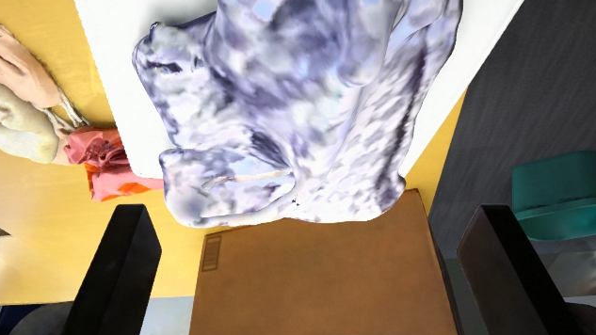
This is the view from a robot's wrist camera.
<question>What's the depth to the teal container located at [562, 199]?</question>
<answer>Roughly 172.3 centimetres</answer>
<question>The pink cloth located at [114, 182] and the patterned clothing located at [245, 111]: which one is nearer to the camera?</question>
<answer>The patterned clothing</answer>
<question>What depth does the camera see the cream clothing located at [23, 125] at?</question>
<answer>Roughly 47.3 centimetres</answer>
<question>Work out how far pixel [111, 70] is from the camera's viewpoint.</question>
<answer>Roughly 26.6 centimetres</answer>
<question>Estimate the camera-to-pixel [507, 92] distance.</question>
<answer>Roughly 150.1 centimetres</answer>
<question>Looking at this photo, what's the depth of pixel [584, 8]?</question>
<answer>Roughly 121.9 centimetres</answer>
